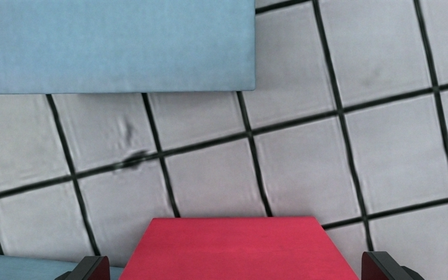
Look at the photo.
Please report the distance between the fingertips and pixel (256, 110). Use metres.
approx 0.066 metres
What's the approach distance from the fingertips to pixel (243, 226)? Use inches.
I'd say 0.8 inches.
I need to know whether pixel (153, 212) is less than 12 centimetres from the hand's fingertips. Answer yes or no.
yes
